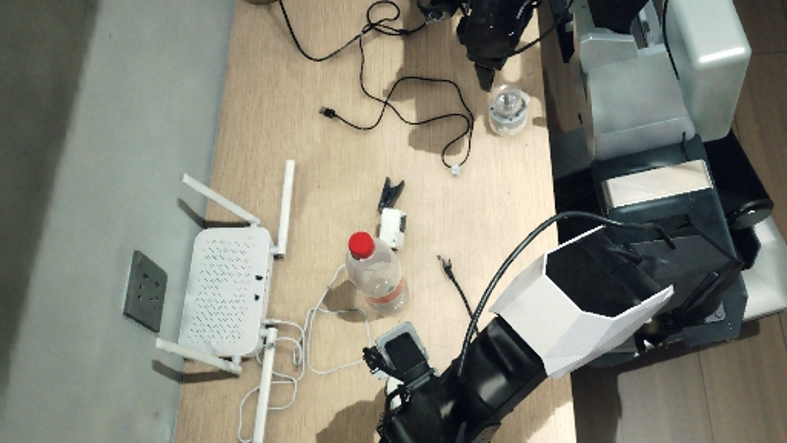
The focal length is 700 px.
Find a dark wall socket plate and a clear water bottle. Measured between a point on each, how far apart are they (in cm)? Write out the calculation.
Dark wall socket plate: at (148, 274), depth ≈ 92.9 cm
Clear water bottle: at (391, 296), depth ≈ 93.7 cm
Gap across the image ≈ 32.2 cm
Depth gap = 93.7 − 92.9 = 0.8 cm
Straight-line distance = √(gap across the image² + depth gap²) = √(32.2² + 0.8²) = 32.2 cm
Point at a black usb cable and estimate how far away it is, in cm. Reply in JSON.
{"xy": [331, 111], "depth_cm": 116.9}
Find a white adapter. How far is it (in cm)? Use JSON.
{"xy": [394, 225], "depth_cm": 101.7}
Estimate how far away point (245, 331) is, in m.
1.00
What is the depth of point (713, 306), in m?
0.87
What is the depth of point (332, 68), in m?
1.22
